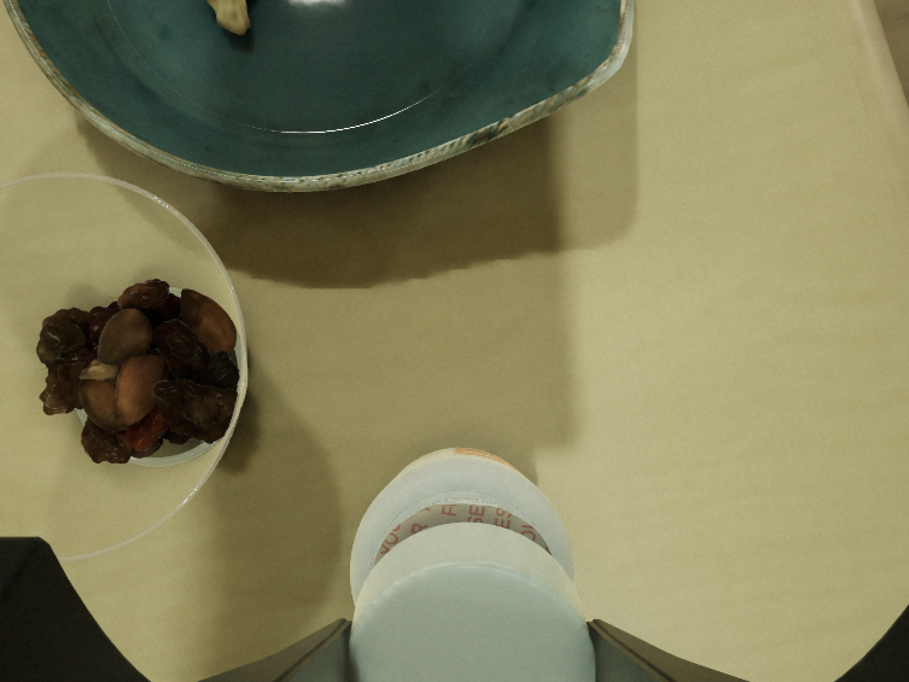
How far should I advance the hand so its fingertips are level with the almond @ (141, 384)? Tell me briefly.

About 9 cm along the axis.

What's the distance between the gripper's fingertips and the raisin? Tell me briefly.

That's about 12 cm.

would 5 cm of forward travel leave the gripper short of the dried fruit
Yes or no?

Yes.

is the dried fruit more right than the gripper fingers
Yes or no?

No.

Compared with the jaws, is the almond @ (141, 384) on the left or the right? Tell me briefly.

Left, I think.

